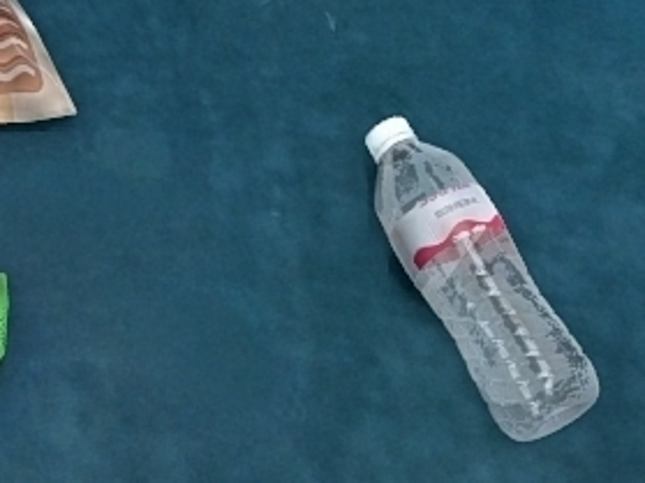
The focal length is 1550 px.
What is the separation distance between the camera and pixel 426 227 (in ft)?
3.172

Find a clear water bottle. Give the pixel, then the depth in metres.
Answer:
[433, 243], 0.963 metres

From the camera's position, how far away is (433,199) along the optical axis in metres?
0.970

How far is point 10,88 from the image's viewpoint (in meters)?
0.982

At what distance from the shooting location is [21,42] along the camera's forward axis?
997 millimetres

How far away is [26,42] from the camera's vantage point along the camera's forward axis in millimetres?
1000

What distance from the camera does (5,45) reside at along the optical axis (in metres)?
0.987
